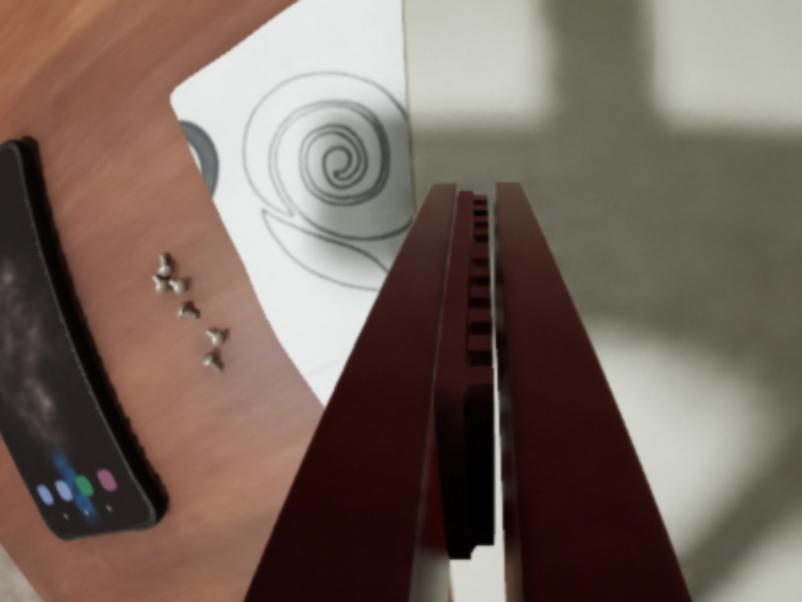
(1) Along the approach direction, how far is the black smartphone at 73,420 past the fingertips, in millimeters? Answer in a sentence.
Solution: In the gripper's forward direction, the gap from the tips to the black smartphone at 73,420 measures 46 mm.
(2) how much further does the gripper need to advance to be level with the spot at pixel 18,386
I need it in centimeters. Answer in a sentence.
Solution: Counting only the direction the gripper points, the spot at pixel 18,386 is ahead of the jaw tips by 4.9 cm.
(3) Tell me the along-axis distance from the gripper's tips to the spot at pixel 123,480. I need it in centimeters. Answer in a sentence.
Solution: The gripper's remaining advance to be level with the spot at pixel 123,480 is 3.8 cm.
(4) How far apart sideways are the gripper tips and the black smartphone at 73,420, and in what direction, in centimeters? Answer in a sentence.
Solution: The arm's lateral step to align the jaws with the black smartphone at 73,420 is 16.3 cm left.
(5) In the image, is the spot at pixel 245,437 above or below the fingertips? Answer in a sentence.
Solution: The spot at pixel 245,437 appears below the fingertips in the image.
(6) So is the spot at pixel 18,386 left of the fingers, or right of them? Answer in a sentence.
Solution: With respect to the fingers, the spot at pixel 18,386 is located on the left.
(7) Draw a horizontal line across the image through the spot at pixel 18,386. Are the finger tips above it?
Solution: Yes.
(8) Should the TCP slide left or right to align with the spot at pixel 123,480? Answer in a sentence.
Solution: To line up with the spot at pixel 123,480, the gripper must shift left.
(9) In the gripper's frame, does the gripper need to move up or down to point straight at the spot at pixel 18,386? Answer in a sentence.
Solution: To aim directly at the spot at pixel 18,386, the end effector must shift, in its own frame, down.
